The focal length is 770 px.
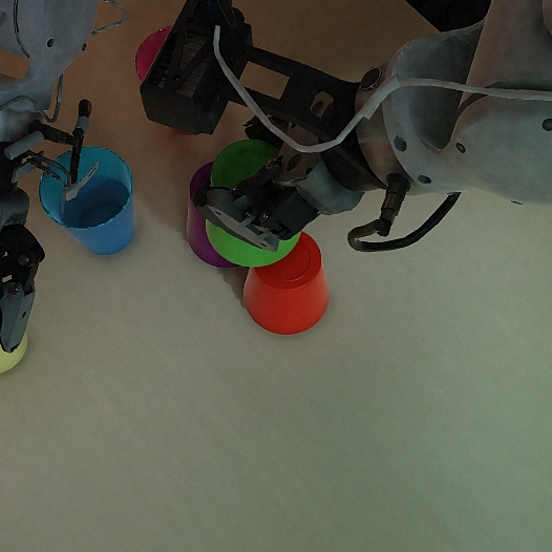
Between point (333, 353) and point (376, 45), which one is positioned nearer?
point (333, 353)

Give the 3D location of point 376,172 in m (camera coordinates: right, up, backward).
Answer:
(0.052, 0.054, -0.399)

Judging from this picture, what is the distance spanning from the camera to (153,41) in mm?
683

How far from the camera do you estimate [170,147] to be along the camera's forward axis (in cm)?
72.9

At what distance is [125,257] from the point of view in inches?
27.09

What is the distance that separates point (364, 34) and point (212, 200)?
375 mm

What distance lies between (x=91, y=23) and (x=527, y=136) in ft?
1.104

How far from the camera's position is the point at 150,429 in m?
0.633

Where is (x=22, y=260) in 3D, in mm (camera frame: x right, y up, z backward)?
(-176, 11, -540)

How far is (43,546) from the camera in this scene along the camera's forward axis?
60.1 cm

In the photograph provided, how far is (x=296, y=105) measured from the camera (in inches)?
15.44

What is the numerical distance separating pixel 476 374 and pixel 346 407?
115 mm

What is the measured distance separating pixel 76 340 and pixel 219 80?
33.8 cm

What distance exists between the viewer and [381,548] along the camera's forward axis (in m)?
0.599

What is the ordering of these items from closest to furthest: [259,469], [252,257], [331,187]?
[331,187], [252,257], [259,469]

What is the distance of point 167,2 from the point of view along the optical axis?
790 millimetres

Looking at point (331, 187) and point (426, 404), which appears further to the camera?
point (426, 404)

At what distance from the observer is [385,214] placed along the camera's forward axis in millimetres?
386

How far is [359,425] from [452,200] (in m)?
0.240

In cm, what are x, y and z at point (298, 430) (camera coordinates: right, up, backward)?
(1.9, -12.7, -63.2)

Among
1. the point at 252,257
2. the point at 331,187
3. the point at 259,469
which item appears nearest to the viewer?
the point at 331,187

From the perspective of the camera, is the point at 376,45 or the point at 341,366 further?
the point at 376,45

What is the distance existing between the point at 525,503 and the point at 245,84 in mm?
457
